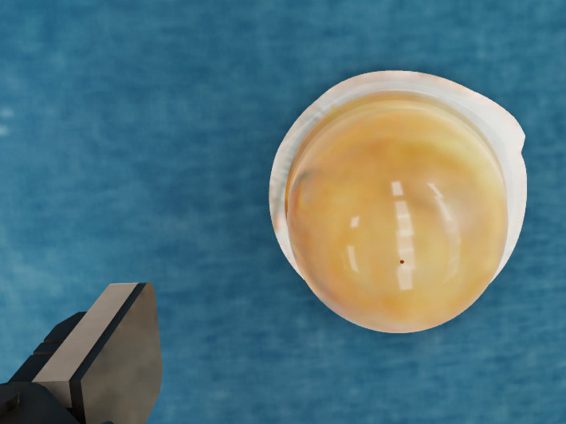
Please tell me the depth of the orange jelly cup near (387, 202) as seen from the camera. Reply in plain English.
In this image, the depth of the orange jelly cup near (387, 202) is roughly 22.4 cm.
Where do I need to move, side to side and up and down, to be pointing at the spot at pixel (371, 123)? Reply in plain English.
In the wrist camera view, aligning the jaws with the spot at pixel (371, 123) takes a move of 0.3 cm to the left and 1.6 cm up.
distance left right from fingers to the spot at pixel (406, 304)? Reply in plain English.
Relative to the jaws, the side-to-side position of the spot at pixel (406, 304) is 0.6 cm to the right.
how much further does the gripper need to advance to be level with the spot at pixel (406, 304)
Reply in plain English.
Looking down the gripper's axis, the fingertips are behind the spot at pixel (406, 304) by 7.0 cm.
If we only count the gripper's forward direction, how far is the spot at pixel (371, 123) from the fingertips? Reply in plain English.
The spot at pixel (371, 123) lies ahead of the gripper tips, along the gripper axis, by 9.7 cm.
